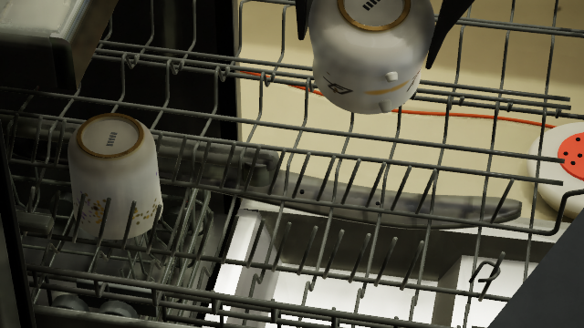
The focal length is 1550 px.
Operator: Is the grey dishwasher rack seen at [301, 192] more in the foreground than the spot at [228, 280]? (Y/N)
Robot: Y
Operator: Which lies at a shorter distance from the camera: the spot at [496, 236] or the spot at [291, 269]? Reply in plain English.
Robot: Should be the spot at [291, 269].
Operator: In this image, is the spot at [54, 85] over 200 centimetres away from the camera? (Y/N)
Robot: N
